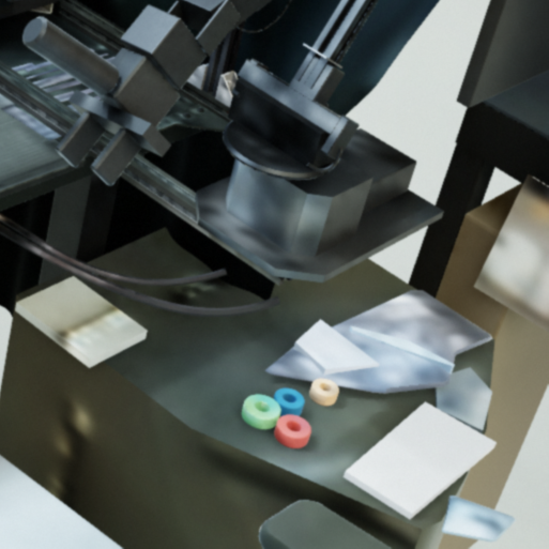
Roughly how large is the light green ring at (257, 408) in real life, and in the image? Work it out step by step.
True size ≈ 3.8 cm
Edges: (243, 406), (279, 418)
Apparent size = √((279 - 243)² + (418 - 406)²) = 38 px
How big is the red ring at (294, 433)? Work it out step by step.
True size ≈ 3.4 cm
Edges: (276, 425), (309, 436)
Apparent size = √((309 - 276)² + (436 - 425)²) = 35 px
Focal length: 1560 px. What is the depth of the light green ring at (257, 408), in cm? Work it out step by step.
Depth = focal length · true size / apparent size = 1560 · 3.8 / 38 = 156.0 cm
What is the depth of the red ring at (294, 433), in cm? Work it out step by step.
Depth = focal length · true size / apparent size = 1560 · 3.4 / 35 = 151.5 cm
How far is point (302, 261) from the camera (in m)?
1.368
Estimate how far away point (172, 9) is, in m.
1.185
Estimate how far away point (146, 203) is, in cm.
184.6
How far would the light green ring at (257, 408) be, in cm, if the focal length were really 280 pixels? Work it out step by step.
Depth = focal length · true size / apparent size = 280 · 3.8 / 38 = 28.0 cm
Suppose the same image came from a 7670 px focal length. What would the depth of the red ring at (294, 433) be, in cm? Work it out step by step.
Depth = focal length · true size / apparent size = 7670 · 3.4 / 35 = 745.1 cm
